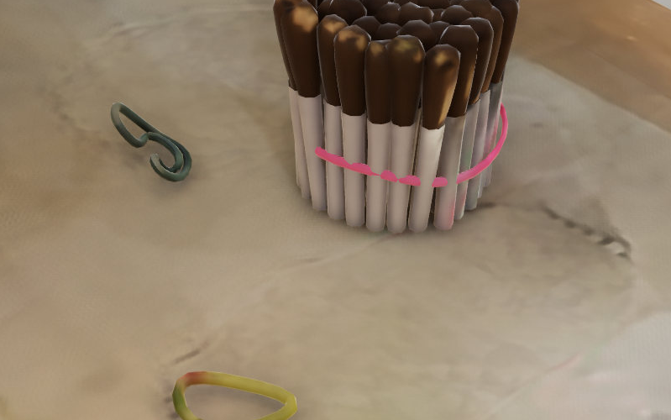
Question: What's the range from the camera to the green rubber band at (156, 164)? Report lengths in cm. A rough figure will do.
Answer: 56 centimeters

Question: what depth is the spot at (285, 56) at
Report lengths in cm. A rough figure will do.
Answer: 54 centimeters

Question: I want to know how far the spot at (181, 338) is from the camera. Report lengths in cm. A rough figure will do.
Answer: 53 centimeters

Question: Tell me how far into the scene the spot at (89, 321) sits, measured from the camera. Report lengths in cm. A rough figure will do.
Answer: 53 centimeters

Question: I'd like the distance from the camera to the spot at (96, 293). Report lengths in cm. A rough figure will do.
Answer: 54 centimeters

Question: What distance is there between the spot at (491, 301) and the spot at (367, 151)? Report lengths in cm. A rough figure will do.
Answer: 5 centimeters

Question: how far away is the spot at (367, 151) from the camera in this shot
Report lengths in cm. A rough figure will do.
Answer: 55 centimeters

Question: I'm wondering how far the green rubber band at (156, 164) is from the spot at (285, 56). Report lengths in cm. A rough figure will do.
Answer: 5 centimeters

